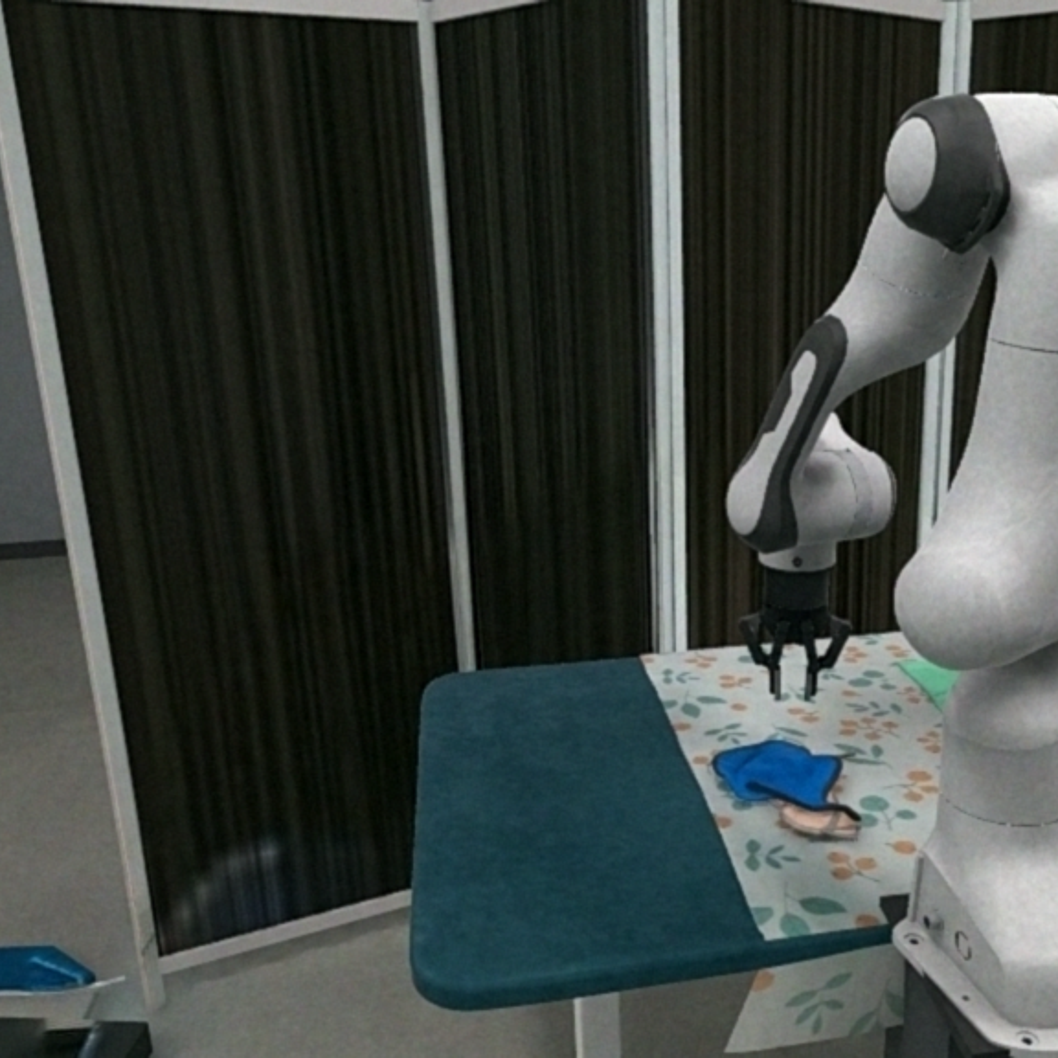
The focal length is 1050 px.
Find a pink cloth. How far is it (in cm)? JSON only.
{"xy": [816, 827], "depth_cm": 110.5}
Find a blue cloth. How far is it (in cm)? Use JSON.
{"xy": [748, 779], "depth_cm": 121.5}
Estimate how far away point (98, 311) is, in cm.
166.6
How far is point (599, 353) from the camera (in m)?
1.748
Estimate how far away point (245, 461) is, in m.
1.814
